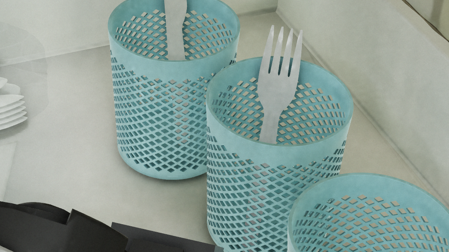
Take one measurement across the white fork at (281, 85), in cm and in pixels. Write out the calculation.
Real span ~ 2.5 cm
Edges: (258, 81), (296, 88)
Apparent span = sqrt((296 - 258)**2 + (88 - 81)**2) = 39 px
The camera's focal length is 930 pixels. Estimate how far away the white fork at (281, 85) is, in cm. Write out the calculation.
Depth = focal length * real span / apparent span = 930 * 2.5 / 39 = 59.6 cm
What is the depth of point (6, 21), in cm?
76.8
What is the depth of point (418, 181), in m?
0.684
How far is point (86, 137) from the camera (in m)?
0.714
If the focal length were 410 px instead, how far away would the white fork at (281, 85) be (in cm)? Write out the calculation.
Depth = focal length * real span / apparent span = 410 * 2.5 / 39 = 26.3 cm
